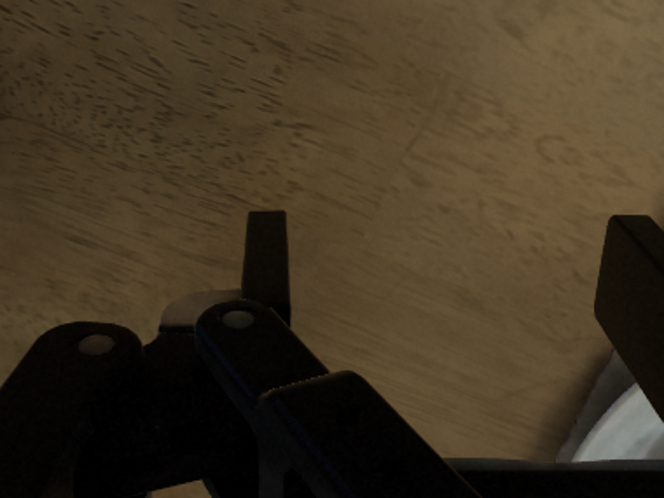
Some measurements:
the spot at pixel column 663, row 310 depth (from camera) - 14.5 cm.
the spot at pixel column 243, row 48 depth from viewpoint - 27.1 cm.
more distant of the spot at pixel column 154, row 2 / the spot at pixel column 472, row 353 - The spot at pixel column 472, row 353.
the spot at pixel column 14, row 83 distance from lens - 27.1 cm.
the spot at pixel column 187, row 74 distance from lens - 27.3 cm.
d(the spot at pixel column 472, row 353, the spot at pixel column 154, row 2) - 15.7 cm.
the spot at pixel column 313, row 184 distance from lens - 29.0 cm.
